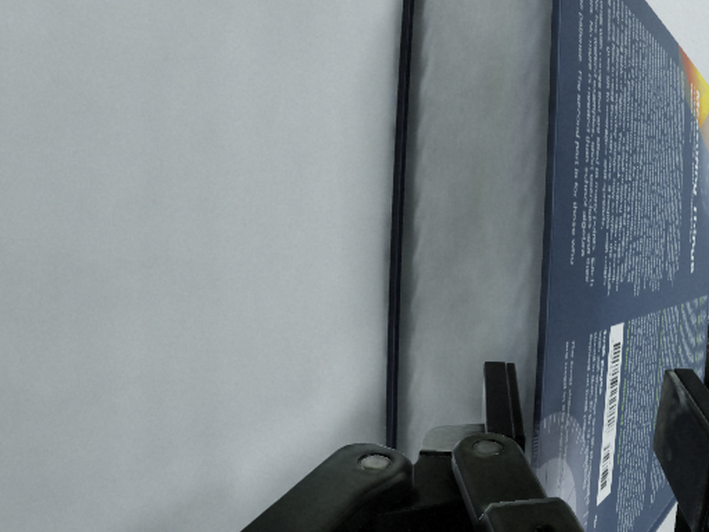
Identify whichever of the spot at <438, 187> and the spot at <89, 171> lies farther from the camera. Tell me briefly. I think the spot at <438, 187>.
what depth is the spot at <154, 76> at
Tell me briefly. About 12.3 cm from the camera.
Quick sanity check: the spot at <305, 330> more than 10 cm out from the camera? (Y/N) Y
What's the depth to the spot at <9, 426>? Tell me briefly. The spot at <9, 426> sits about 10.3 cm away.
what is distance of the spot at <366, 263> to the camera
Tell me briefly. Estimated at 17.7 cm.
